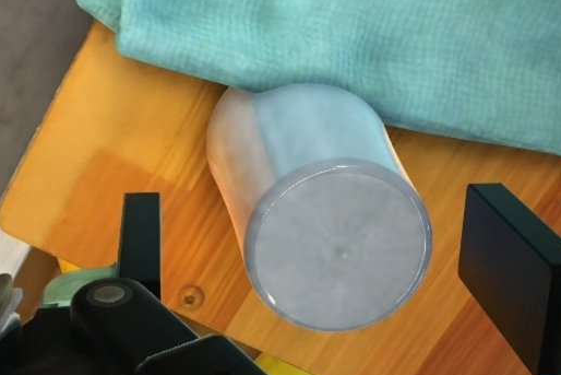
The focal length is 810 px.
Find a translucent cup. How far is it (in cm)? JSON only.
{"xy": [289, 147], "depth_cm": 17.1}
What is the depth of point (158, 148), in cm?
22.6
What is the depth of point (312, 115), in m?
0.183
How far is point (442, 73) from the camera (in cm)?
20.6
